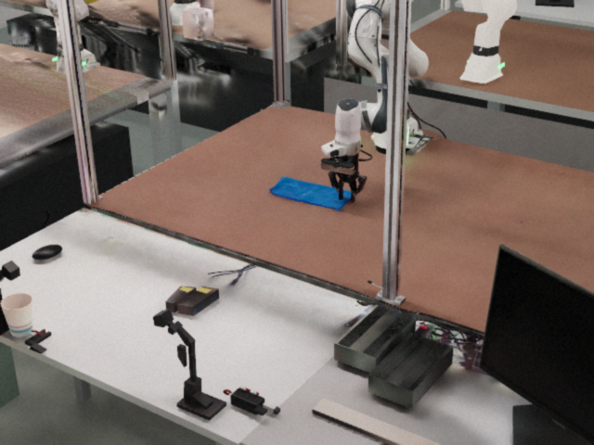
Does the blue towel seen at (295, 190) appear closer to the camera than point (533, 331) in this picture? Reply YES or NO.
Answer:
NO
Give the 3D distance separating the blue towel seen at (295, 190) and point (111, 247).
Answer:
2.3 feet
What's the range from the camera to the paper cup seen at (21, 327)?
Answer:
8.9 feet
Could you check which is nearer to the camera, point (504, 441) or point (4, 300)?
Answer:
point (504, 441)
Does the computer mouse seen at (52, 252) lie beyond 4.6 feet of the camera? Reply YES or NO.
Answer:
YES
